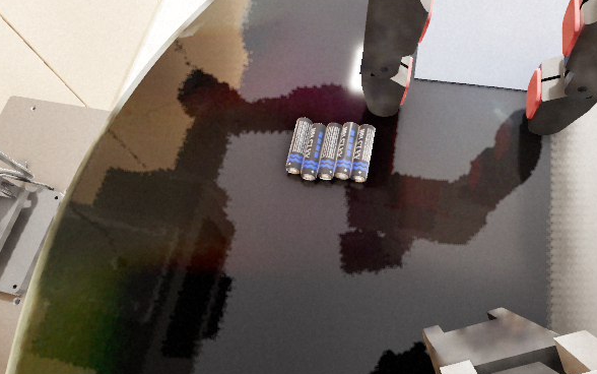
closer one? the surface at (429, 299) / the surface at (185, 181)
The surface at (429, 299).
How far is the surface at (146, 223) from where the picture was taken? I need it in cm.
36.8 cm.
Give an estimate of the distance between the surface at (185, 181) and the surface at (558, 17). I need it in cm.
37.8 cm.
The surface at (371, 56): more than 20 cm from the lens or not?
Yes.
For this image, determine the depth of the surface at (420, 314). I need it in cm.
31.9 cm.
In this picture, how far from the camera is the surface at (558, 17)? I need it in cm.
41.2 cm.
